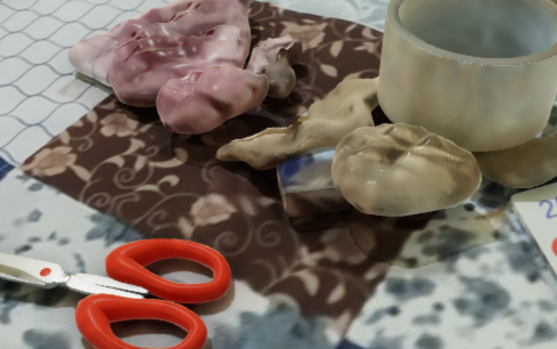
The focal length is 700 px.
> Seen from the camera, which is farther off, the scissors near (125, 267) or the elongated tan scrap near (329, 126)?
The elongated tan scrap.
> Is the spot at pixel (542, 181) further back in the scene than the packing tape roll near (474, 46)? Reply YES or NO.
NO.
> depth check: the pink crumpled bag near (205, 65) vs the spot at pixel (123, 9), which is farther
The spot at pixel (123, 9).
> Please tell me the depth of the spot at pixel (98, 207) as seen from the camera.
Approximately 34 centimeters.
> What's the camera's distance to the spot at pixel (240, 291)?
Approximately 29 centimeters.
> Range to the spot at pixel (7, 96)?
Approximately 42 centimeters.
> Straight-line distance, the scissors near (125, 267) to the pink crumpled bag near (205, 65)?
Approximately 13 centimeters.
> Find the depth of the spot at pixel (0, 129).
Approximately 39 centimeters.
